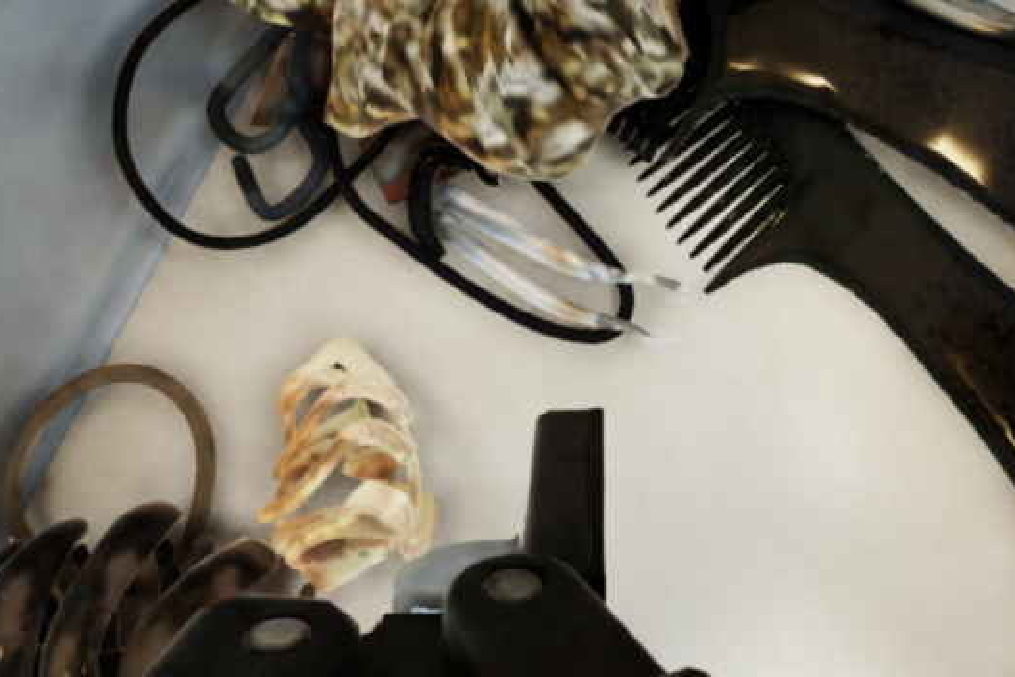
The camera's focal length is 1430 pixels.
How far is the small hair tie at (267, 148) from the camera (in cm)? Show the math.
Real size ≈ 4.3 cm
Endpoints: (258, 38), (274, 220)
Size in pixels = √((274 − 258)² + (220 − 38)²) = 183 px
Depth = focal length × real size / size in pixels = 1430 × 4.3 / 183 = 33.6 cm
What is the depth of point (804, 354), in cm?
29.2
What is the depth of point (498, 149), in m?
0.278
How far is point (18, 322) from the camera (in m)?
0.333
